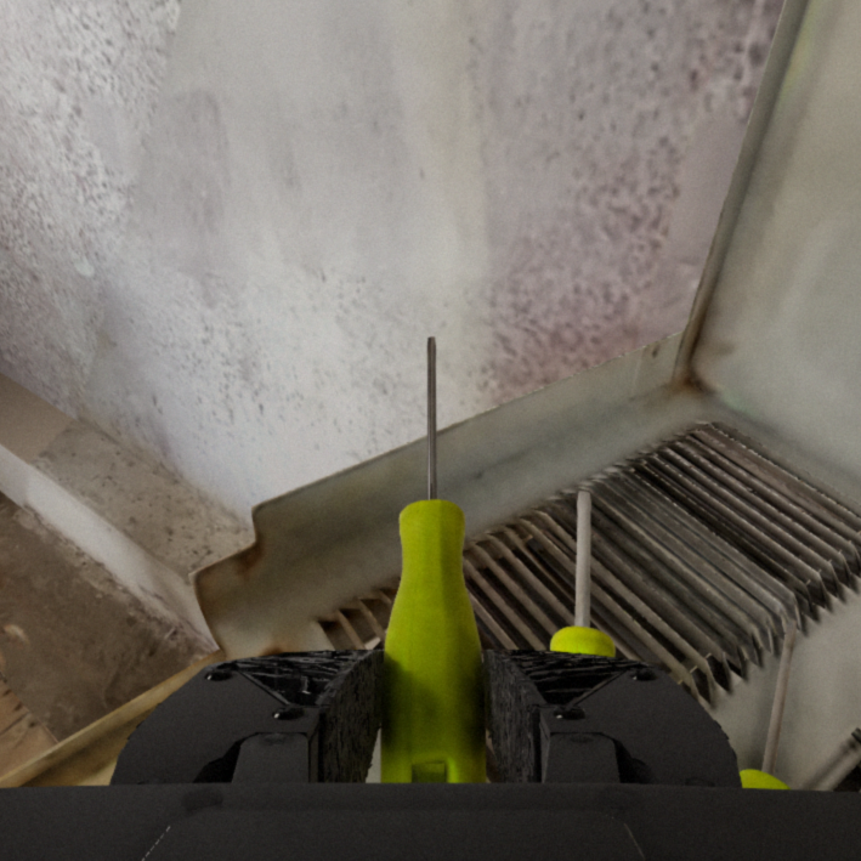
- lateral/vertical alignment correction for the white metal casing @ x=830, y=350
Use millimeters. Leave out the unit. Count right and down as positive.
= (182, -108)
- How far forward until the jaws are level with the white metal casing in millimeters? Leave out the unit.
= 132
